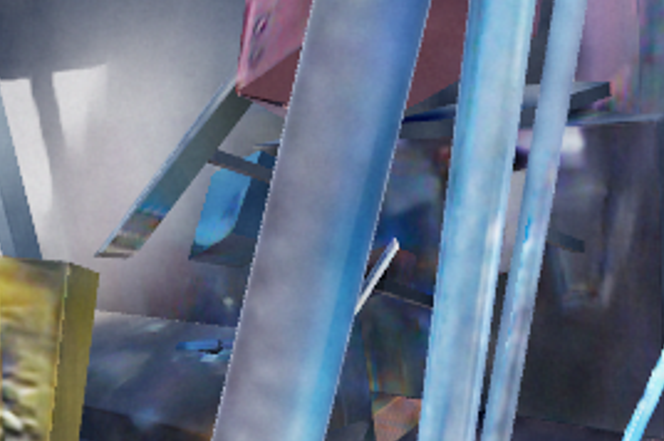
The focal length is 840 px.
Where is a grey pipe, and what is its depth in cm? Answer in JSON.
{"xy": [278, 303], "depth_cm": 34.7}
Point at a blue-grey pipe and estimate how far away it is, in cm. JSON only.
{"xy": [504, 390], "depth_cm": 43.1}
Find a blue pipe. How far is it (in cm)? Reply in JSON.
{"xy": [476, 214], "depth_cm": 37.5}
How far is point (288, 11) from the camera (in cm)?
47.3
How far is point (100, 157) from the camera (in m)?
1.189
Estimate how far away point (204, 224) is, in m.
0.813
